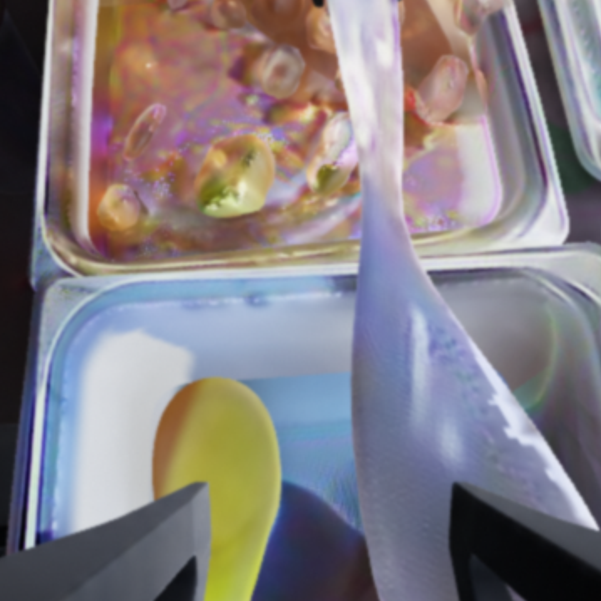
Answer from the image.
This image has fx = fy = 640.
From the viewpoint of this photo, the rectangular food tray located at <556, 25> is 13 inches away.
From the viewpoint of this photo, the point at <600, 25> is 13 inches away.
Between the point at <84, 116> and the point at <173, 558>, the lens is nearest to the point at <173, 558>.
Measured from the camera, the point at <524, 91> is 13 inches away.
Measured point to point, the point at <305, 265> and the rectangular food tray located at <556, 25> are 8 inches apart.
